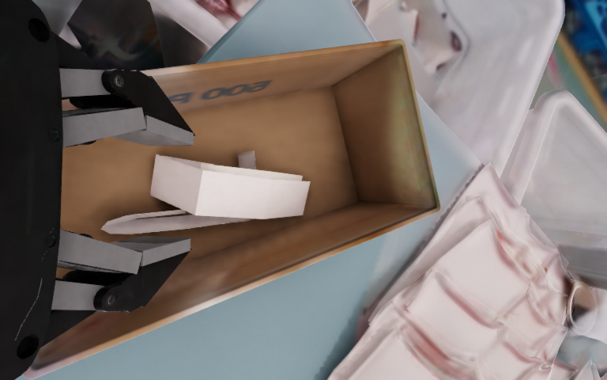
camera range to the spot at 506,77: 31.4 inches
the spot at 534,194 depth from viewpoint: 48.6 inches
Distance (the spot at 464,20, the spot at 186,189): 40.4 inches
farther object (the spot at 186,189 | the spot at 464,20): The spot at 464,20
est. distance the spot at 303,61 to the spot at 506,77: 31.5 inches
the spot at 439,264 z-depth: 13.8 inches
the spot at 186,222 observed depth: 10.3 inches
